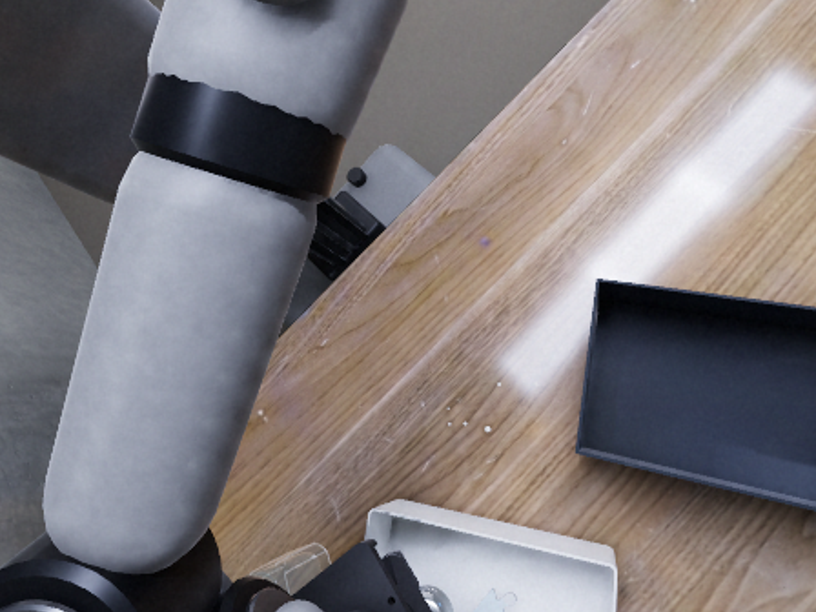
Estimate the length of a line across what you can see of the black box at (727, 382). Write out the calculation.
Real size ≈ 12.2 cm
Edges: (714, 486), (739, 296)
Size in pixels = √((739 - 714)² + (486 - 296)²) = 192 px
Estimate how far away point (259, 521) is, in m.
0.495
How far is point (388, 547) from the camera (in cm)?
44.9
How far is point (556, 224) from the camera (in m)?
0.492
